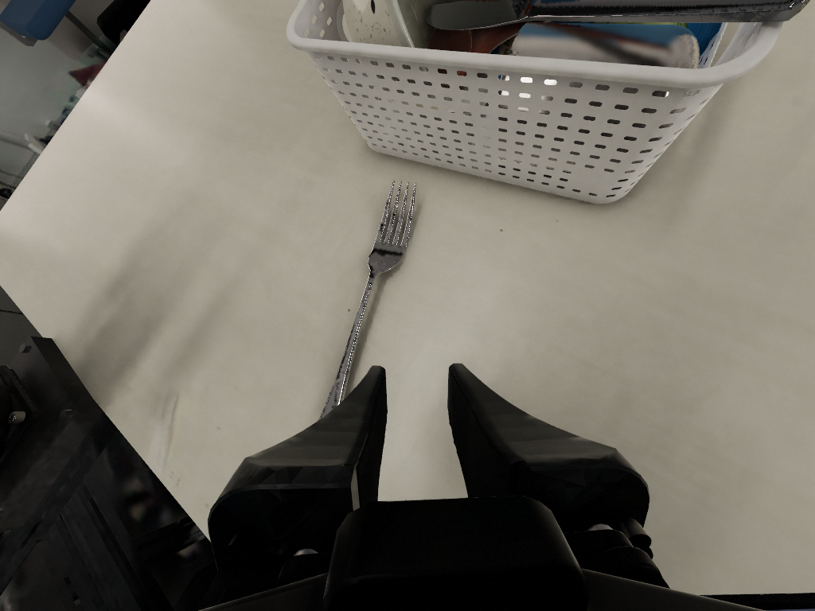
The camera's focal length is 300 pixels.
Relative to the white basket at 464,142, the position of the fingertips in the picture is lower.
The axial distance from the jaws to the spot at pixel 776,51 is 10.6 centimeters.
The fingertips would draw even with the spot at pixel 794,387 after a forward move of 1.4 centimeters.
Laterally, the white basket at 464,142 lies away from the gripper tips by 3.3 centimeters to the right.
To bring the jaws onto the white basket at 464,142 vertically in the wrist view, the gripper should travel 11.0 centimeters up.
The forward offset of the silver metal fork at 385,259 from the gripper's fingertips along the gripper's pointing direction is 10.8 centimeters.
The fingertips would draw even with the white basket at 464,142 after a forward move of 9.8 centimeters.
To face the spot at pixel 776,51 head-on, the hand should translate 21.9 centimeters to the right and 16.0 centimeters up.
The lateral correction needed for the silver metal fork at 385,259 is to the left.
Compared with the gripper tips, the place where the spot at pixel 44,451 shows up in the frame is lower.
